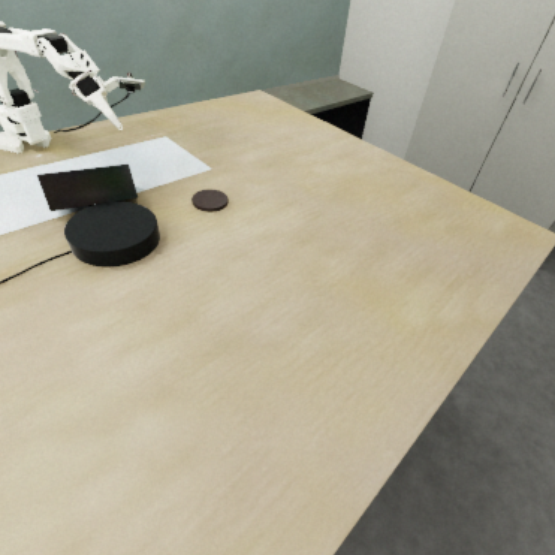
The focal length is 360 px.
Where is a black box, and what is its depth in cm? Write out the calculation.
Pixel: (74, 187)
Edges: (85, 169), (89, 204)
Size in the image = sqrt((89 - 85)**2 + (204 - 169)**2) = 35 px
Actual size ~ 6.3 cm
Distance from the camera = focal length * actual size / size in the image = 360 * 6.3 / 35 = 64.8 cm
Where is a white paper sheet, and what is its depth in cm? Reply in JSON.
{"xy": [5, 195], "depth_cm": 72.0}
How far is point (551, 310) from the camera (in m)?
1.819
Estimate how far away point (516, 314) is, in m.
1.763
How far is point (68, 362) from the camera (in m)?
0.492
